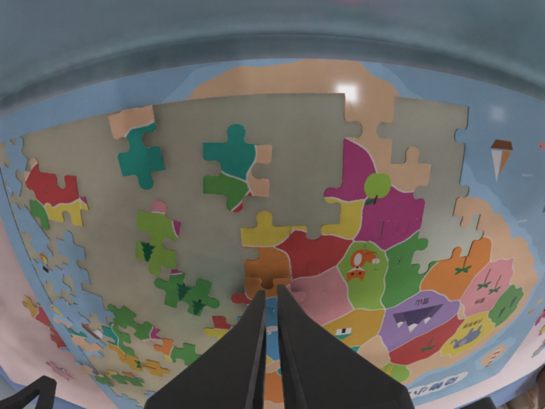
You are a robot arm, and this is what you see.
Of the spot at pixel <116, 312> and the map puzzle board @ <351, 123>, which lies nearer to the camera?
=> the map puzzle board @ <351, 123>
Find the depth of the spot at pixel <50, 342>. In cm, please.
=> roughly 16 centimetres
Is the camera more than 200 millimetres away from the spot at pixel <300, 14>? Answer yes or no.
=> no
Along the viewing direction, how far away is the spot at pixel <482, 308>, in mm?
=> roughly 144 millimetres
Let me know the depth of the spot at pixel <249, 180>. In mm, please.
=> roughly 105 millimetres
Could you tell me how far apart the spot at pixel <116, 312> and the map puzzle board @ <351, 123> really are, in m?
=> roughly 0.16 metres
